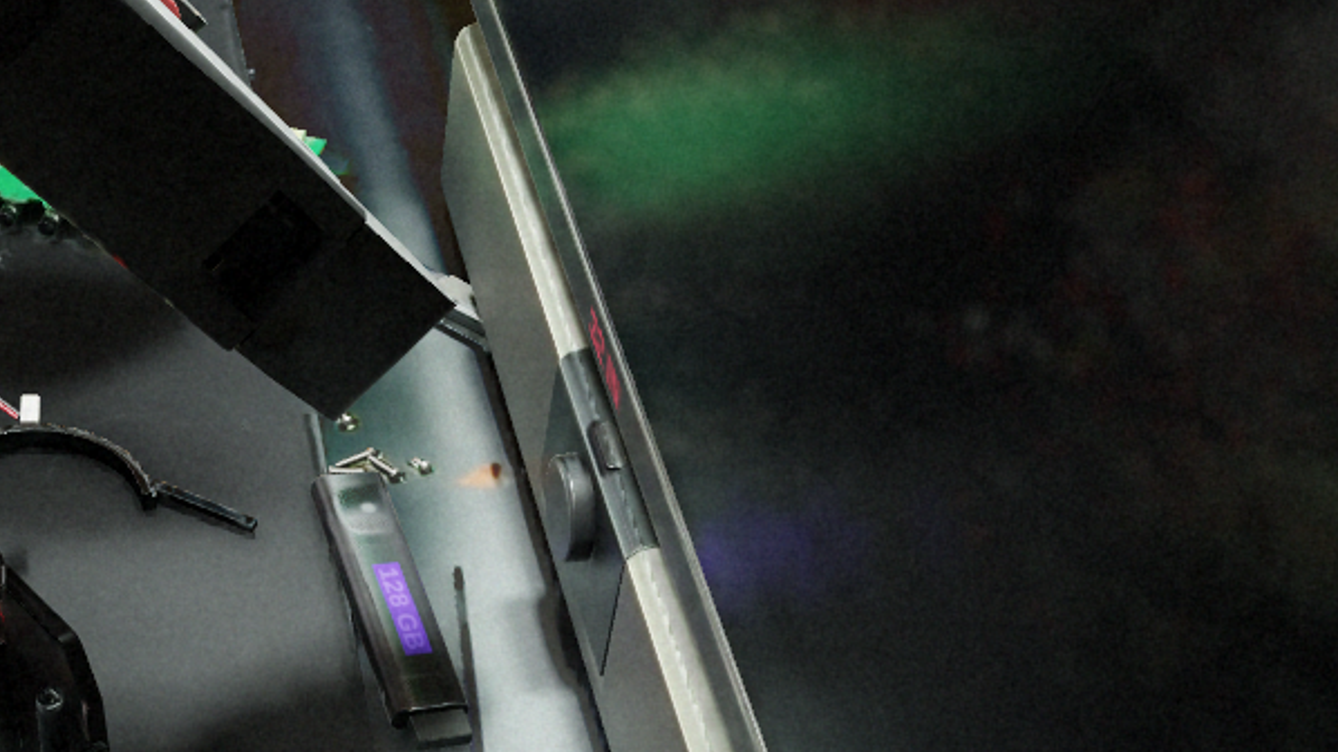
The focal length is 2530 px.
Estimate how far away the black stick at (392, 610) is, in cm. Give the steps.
True size: about 2.1 cm
Opposite edges: (355, 624), (428, 597)
Size in pixels = sqrt((428 - 355)^2 + (624 - 597)^2) = 78 px
Distance = focal length * true size / size in pixels = 2530 * 2.1 / 78 = 68.1 cm
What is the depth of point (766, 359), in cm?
47.2
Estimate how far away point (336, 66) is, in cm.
84.7
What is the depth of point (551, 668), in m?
0.659
